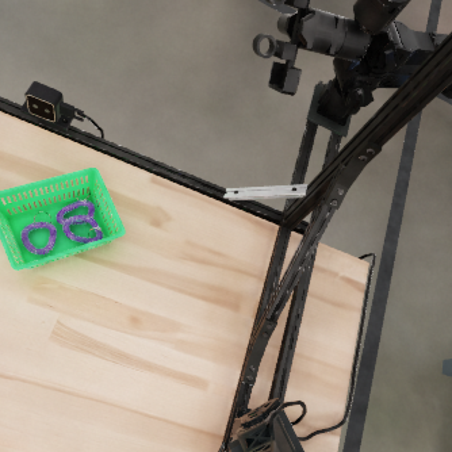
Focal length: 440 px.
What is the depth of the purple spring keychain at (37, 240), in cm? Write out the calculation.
Real size ≈ 4.9 cm
Edges: (33, 253), (43, 222)
Size in the image = √((43 - 33)² + (253 - 222)²) = 33 px
Depth = focal length × real size / size in the image = 440 × 4.9 / 33 = 65.3 cm
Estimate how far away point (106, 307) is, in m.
0.657
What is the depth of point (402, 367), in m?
1.786
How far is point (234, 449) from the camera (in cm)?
49.8
